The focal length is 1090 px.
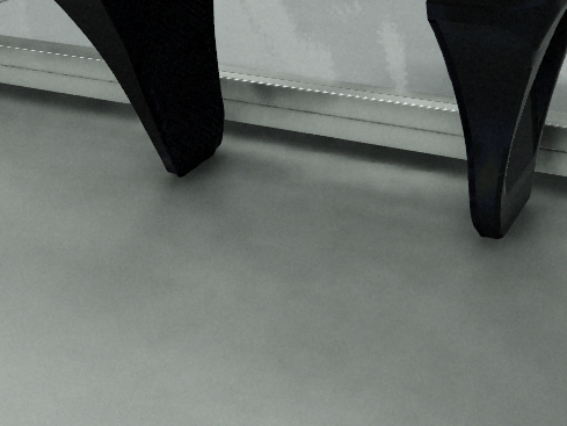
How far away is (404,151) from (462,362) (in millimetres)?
106

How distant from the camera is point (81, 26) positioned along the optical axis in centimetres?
28.0

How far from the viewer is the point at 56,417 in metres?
0.214

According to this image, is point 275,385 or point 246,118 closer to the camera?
point 275,385

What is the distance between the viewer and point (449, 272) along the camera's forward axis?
0.819 feet

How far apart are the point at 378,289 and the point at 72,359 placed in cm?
6.8

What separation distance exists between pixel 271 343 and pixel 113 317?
3.9 cm

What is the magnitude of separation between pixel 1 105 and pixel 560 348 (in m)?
0.227

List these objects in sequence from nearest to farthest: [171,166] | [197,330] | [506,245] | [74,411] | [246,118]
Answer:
[74,411] < [197,330] < [506,245] < [171,166] < [246,118]

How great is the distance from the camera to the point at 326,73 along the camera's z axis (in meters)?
0.334

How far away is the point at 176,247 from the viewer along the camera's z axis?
0.272 meters

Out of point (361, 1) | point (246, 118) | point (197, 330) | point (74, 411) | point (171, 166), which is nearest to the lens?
point (74, 411)

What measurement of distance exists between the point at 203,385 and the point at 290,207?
3.09 inches

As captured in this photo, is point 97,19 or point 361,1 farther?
point 361,1

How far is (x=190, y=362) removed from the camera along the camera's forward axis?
0.744 feet

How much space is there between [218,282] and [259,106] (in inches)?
3.31

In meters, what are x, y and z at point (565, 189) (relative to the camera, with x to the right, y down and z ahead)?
(0.073, -0.006, 0.282)

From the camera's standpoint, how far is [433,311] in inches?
9.27

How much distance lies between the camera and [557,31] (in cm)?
24.6

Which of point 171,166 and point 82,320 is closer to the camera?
point 82,320

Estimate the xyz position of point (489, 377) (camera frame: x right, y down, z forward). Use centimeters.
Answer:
(4.0, 3.2, 21.2)

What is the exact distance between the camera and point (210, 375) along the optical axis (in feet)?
0.728

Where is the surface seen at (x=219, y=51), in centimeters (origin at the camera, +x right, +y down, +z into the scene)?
(-2.1, -5.3, 36.2)
